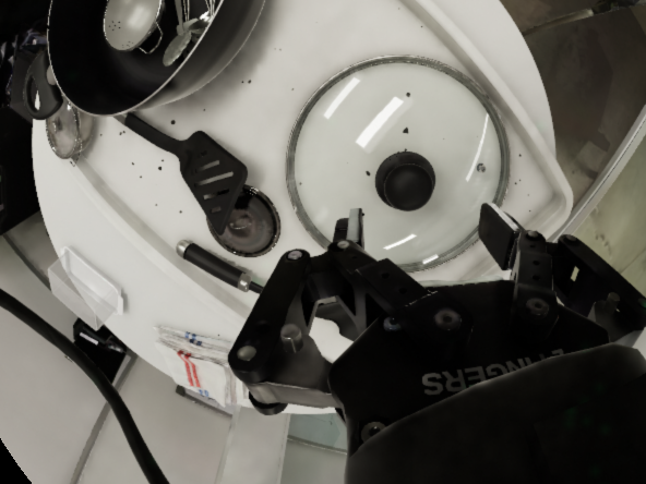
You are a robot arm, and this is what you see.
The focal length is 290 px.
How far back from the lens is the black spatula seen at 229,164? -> 278 mm
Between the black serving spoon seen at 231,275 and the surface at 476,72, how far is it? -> 364 mm
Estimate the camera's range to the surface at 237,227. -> 347 mm
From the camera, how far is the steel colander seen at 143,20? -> 228 mm
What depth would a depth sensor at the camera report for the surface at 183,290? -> 430 mm
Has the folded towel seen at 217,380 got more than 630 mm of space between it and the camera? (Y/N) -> N
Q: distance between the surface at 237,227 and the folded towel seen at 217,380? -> 305 mm
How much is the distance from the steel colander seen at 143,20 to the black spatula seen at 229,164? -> 224 mm
